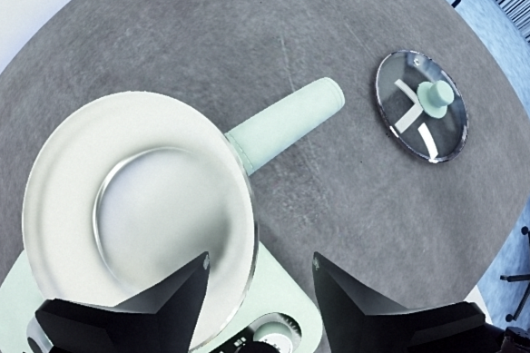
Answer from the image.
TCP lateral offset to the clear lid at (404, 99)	right 0.17 m
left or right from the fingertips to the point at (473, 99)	right
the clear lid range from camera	0.25 m
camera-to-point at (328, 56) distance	0.27 m
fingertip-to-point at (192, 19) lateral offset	left 0.09 m
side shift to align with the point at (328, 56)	right 0.08 m
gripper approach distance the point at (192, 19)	0.23 m
